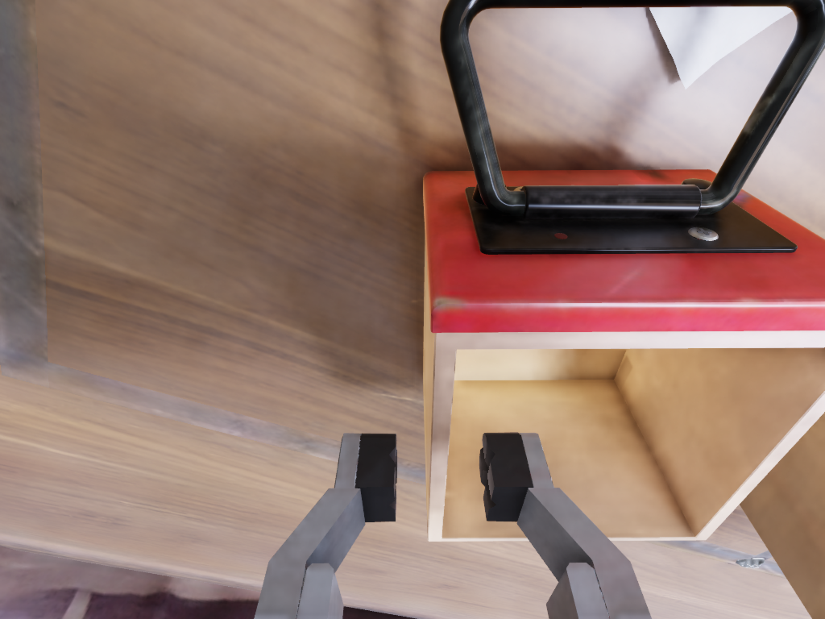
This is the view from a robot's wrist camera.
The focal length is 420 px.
**Question:** Lateral offset, tool tip to pixel (171, 18), in cm? Leave out the unit. Count right as positive.
**Answer:** -8.6

**Question:** Does reaching pixel (22, 75) mean moving the hand left or right?
**Answer:** left

**Question:** How far in the gripper's pointing direction does pixel (171, 18) lie beyond the fingertips, in cm? Leave out the unit.
**Answer:** 9.3

